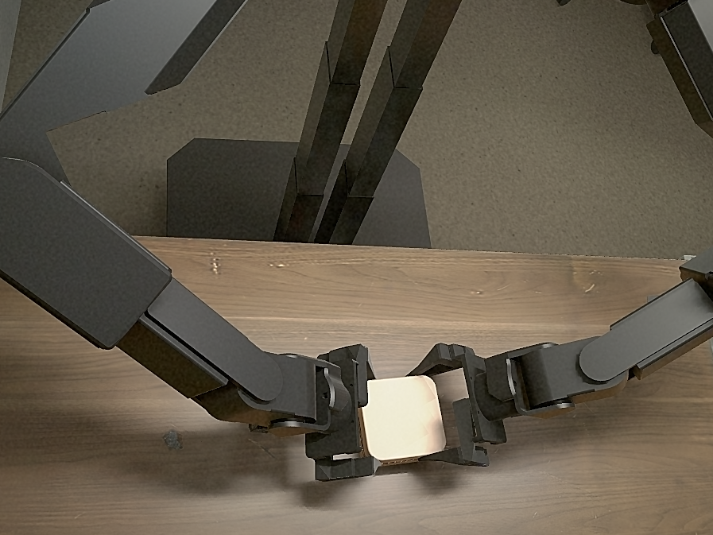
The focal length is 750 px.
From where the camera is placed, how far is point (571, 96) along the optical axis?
2.411 meters

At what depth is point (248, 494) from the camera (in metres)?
0.875

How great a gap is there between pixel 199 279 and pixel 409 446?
0.339 metres

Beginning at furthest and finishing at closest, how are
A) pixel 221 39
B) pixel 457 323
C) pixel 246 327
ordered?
pixel 221 39
pixel 457 323
pixel 246 327

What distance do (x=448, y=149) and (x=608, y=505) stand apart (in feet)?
4.662

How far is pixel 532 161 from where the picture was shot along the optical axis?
2.270 m

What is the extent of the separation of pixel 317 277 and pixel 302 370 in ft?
0.888

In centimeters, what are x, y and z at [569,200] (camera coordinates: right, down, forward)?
(63.9, -20.0, 224.0)

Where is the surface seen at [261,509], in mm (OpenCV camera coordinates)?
(-109, 280, 872)

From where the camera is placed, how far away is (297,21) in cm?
229.5

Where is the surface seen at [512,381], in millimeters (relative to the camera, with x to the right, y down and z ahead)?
(171, 126, 822)

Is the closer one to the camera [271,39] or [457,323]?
[457,323]

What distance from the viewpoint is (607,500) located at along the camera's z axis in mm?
964

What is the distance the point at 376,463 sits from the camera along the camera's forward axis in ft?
2.749

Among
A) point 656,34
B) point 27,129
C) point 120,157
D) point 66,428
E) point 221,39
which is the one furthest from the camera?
point 221,39

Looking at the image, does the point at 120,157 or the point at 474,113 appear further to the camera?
the point at 474,113

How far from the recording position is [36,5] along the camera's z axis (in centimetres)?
211.9

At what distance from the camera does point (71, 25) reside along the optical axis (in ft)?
6.948

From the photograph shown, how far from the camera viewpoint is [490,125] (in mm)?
2291

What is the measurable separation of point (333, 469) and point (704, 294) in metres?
0.436

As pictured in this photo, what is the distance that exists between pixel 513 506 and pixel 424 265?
1.104 ft

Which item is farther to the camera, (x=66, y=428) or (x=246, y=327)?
(x=246, y=327)

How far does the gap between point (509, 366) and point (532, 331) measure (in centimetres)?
22.2
